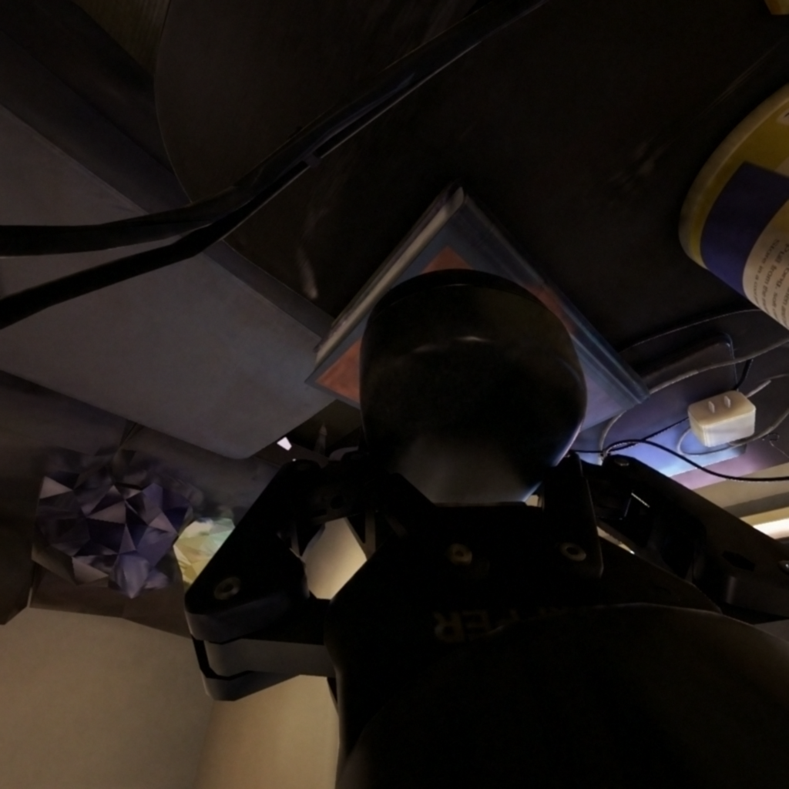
Query: My fingers vs the white power adapter near column 733, row 421: how far apart, left to right?
(1) right: 12.2 in (2) left: 12.2 in
Result: 1
Query: My fingers vs the long white cable near column 777, row 344: how far apart, left to right?
(1) left: 11.0 in (2) right: 11.0 in
Result: 2
Query: Looking through the gripper camera, what's the vertical distance between the gripper's aim line and the long white cable near column 777, row 344?
(1) down: 1.2 in (2) up: 1.2 in
Result: 2
Query: how far do I still have to push forward to be even with the white power adapter near column 733, row 421
(1) 8.2 in (2) 14.8 in (3) 4.5 in
Result: 3
